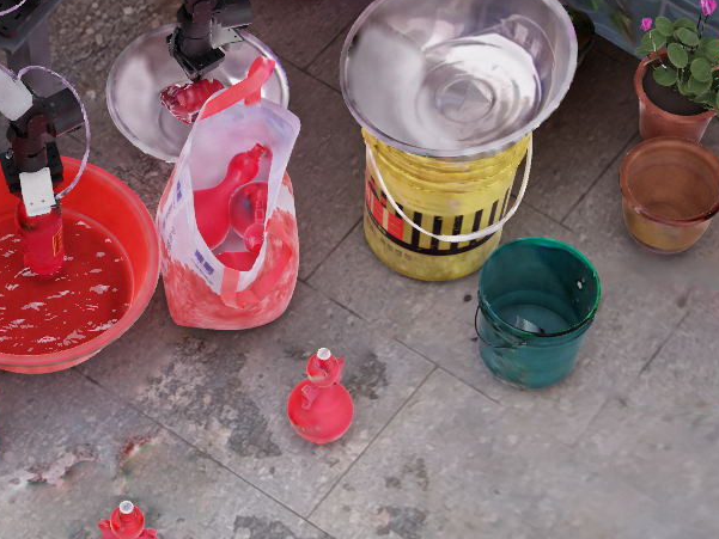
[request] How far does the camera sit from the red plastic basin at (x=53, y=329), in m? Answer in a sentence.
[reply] The camera is separated from the red plastic basin at (x=53, y=329) by 4.40 m.
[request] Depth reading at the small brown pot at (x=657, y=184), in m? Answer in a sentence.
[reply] Relative to the camera, the small brown pot at (x=657, y=184) sits at a depth of 4.67 m.
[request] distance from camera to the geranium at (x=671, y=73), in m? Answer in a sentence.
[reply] The geranium at (x=671, y=73) sits 4.54 m from the camera.
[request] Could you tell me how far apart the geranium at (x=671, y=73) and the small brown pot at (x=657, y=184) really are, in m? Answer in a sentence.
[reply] As the crow flies, the geranium at (x=671, y=73) to the small brown pot at (x=657, y=184) is 0.24 m.
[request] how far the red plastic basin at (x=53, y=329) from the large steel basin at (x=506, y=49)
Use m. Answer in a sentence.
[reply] The estimated distance from the large steel basin at (x=506, y=49) to the red plastic basin at (x=53, y=329) is 0.95 m.
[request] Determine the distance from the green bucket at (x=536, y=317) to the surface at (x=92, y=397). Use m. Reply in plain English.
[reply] Straight-line distance, the green bucket at (x=536, y=317) to the surface at (x=92, y=397): 0.82 m.
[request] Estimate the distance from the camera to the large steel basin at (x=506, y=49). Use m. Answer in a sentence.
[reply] The large steel basin at (x=506, y=49) has a depth from the camera of 4.39 m.
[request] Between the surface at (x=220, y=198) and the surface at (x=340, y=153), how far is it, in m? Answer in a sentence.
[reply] Measured in 3D, the distance from the surface at (x=340, y=153) to the surface at (x=220, y=198) is 0.32 m.
